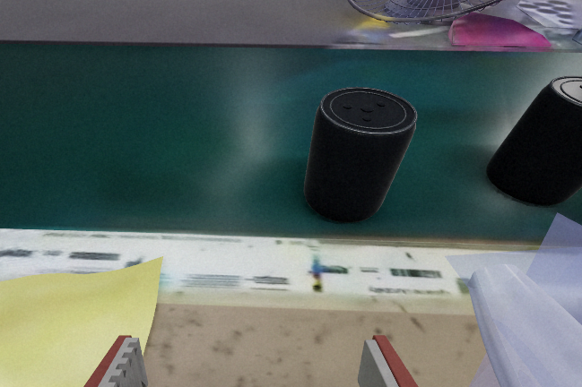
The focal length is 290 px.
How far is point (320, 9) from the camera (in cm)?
64.9
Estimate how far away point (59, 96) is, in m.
0.398
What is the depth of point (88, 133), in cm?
33.9
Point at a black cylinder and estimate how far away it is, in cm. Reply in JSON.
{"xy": [546, 139], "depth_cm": 22.9}
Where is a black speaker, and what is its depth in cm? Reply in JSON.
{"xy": [383, 133], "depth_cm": 18.3}
